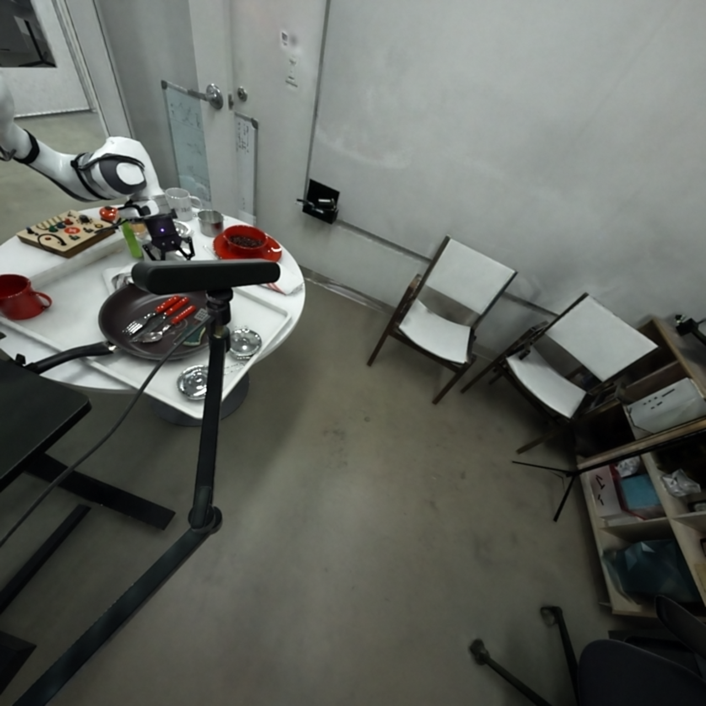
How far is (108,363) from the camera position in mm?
699

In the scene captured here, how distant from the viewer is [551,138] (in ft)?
4.163

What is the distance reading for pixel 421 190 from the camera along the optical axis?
1.573 metres

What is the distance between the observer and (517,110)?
4.070 feet

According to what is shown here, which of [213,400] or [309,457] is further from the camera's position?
[309,457]

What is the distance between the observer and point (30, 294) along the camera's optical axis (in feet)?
2.271

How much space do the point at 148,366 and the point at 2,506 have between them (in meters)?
0.960

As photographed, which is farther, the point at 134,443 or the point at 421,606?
the point at 134,443

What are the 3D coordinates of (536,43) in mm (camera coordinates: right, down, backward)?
(726, -1225, -1099)

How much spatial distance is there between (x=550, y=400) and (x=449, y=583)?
1049 mm

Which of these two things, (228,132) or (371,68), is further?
(228,132)

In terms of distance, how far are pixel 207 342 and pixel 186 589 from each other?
0.950 metres

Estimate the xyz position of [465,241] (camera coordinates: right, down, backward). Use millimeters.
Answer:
(685, -675, -1688)

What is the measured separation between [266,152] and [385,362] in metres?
1.523

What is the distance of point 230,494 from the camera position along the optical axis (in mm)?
1225

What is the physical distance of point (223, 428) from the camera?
138.6 centimetres

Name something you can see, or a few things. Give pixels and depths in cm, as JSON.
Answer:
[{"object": "armchair", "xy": [483, 278], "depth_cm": 167.1}, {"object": "swivel chair", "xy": [618, 666], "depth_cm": 77.6}, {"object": "red cup", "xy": [26, 306], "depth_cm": 69.4}, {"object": "steel pot", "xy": [214, 220], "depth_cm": 115.3}]

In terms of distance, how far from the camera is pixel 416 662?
1.054 m
